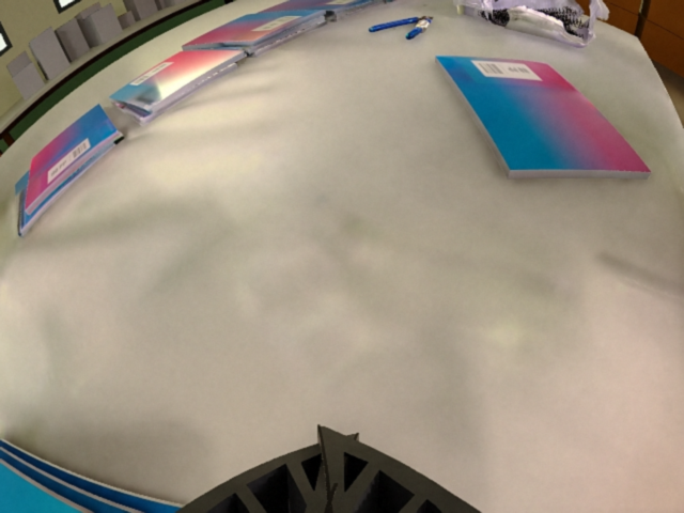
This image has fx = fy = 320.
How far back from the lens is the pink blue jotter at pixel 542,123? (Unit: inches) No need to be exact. It's about 8 in away.
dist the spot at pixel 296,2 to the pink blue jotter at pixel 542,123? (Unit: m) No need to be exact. approx 0.55 m
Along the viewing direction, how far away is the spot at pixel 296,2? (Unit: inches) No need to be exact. Its depth is about 20 in.
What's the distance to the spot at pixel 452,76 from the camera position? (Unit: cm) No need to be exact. 26 cm or so.
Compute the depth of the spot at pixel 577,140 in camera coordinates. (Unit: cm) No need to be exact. Roughly 19 cm.
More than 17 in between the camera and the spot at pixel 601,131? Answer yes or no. No.
